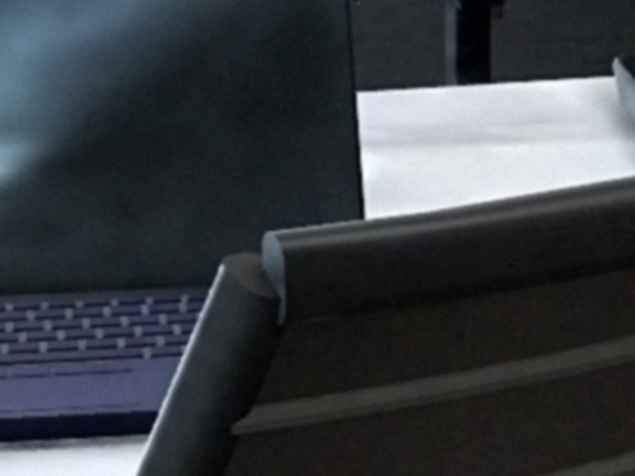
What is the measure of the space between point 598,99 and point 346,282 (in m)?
1.57

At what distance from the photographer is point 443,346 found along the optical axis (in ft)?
5.36

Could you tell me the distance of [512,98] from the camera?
3155 millimetres

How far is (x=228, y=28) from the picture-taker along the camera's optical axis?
2.72m

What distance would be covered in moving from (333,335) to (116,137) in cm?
111.4

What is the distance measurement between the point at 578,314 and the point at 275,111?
3.520 feet

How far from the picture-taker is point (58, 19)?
2716 mm

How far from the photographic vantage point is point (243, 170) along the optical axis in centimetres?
271.9

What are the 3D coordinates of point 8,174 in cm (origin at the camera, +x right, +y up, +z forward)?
(-16.0, 3.3, 271.2)

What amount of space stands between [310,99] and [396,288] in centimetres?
113.9

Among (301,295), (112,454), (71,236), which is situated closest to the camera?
(301,295)

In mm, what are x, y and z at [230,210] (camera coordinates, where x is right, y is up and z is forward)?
(-45, 14, 2718)

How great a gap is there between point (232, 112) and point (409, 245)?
1138mm

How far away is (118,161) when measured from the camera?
2.72 meters

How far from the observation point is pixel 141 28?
107.02 inches

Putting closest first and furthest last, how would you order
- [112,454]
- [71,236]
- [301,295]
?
[301,295], [112,454], [71,236]

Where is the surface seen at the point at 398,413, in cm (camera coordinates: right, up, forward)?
(2.5, -5.5, 164.3)

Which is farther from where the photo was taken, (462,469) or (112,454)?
(112,454)

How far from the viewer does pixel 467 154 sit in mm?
3026

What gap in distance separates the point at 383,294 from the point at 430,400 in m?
0.06

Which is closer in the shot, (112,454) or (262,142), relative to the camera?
(112,454)

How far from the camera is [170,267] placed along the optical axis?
8.909ft

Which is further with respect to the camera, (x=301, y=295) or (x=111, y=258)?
(x=111, y=258)
